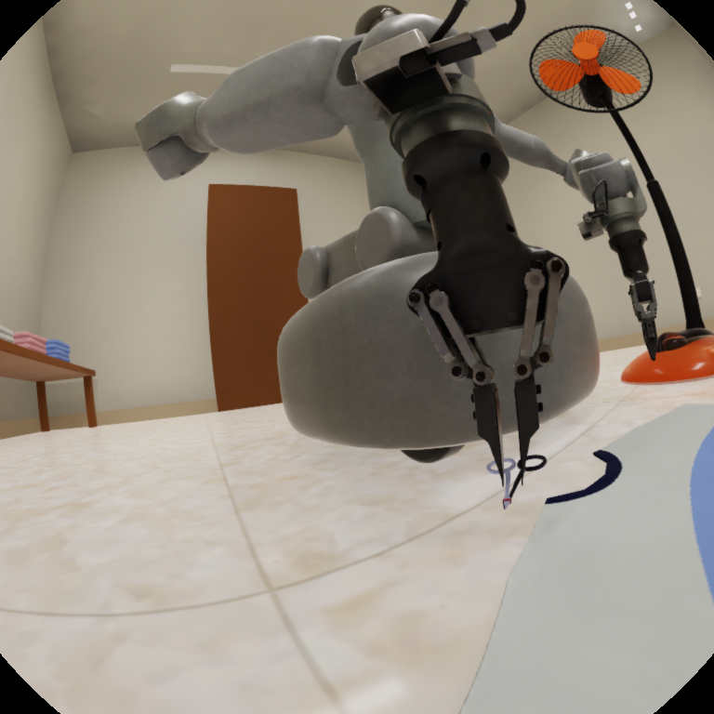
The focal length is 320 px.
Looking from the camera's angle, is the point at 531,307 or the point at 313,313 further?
the point at 313,313

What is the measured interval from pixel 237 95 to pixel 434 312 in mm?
279

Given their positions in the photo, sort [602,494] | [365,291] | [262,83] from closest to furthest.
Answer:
[602,494], [262,83], [365,291]

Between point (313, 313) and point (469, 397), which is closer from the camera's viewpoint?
point (469, 397)

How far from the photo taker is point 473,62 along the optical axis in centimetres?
15.4

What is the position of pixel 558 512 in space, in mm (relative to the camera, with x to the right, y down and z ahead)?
(136, 106, 169)

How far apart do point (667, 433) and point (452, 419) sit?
0.821 feet

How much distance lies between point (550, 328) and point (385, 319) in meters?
0.20

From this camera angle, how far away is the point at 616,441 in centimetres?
25.7

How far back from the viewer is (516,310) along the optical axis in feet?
0.49

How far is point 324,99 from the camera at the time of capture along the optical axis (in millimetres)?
195

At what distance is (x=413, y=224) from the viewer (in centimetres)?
51.7

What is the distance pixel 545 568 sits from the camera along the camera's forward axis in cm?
11.8

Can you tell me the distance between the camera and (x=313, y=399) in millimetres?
405

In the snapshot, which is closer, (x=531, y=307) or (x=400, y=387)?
(x=531, y=307)

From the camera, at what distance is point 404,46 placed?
0.10 metres

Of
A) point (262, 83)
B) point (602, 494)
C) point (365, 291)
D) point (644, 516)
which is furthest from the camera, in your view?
point (365, 291)

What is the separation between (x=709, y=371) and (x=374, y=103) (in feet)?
2.35

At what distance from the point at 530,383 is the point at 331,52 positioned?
11.64 inches

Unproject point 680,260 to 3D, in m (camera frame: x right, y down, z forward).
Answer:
(0.859, -0.255, 0.506)

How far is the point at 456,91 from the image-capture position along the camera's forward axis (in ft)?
0.45

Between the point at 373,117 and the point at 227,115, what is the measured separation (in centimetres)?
14.3

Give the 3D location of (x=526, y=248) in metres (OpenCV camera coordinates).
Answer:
(0.089, -0.057, 0.144)
